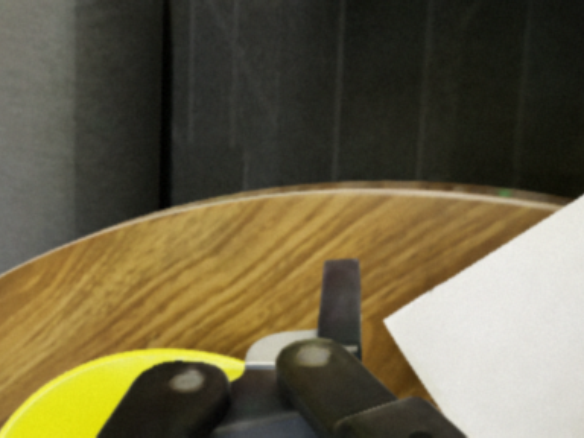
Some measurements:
Query: Which of the spot at column 146, row 257 and the spot at column 187, row 69 is the camera farther from?
Result: the spot at column 187, row 69
Query: What distance separates the spot at column 151, row 155 from the camera?
Result: 4.4 ft
Query: Can you tell me which is farther away, the spot at column 44, row 187 or the spot at column 311, row 63?
Result: the spot at column 311, row 63
Query: From where the camera sits, does the spot at column 298, row 314 lie nearer than the spot at column 330, row 85?
Result: yep
Query: how far away is the spot at column 330, row 85 from the spot at column 146, row 257
Result: 3.4 ft
